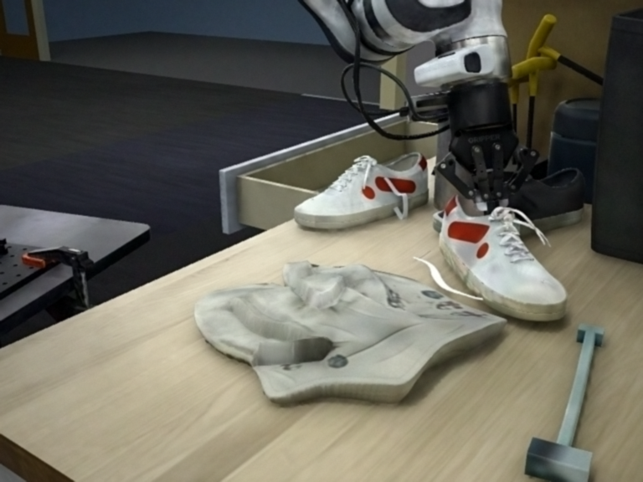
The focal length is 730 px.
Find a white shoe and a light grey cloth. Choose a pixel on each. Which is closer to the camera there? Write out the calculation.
White shoe: pixel (480, 256), depth: about 82.2 cm
Light grey cloth: pixel (355, 353), depth: about 65.9 cm
Depths: 65.9 < 82.2
Closer: light grey cloth
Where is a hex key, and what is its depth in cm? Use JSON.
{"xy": [542, 63], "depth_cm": 114.9}
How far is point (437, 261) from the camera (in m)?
0.935
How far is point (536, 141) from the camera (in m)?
1.302
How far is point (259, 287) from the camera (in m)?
0.834
